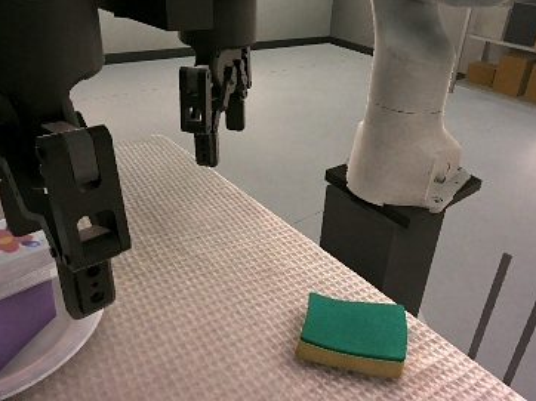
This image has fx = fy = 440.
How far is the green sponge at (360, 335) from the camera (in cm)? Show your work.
Physical span ≈ 9.5 cm
Endpoints: (302, 326), (406, 343)
Span in the image = sqrt((406 - 302)^2 + (343 - 326)^2) = 105 px
Depth = focal length * physical span / span in the image = 440 * 9.5 / 105 = 39.8 cm
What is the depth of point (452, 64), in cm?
57.7
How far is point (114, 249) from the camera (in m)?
0.191
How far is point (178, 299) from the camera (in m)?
0.445
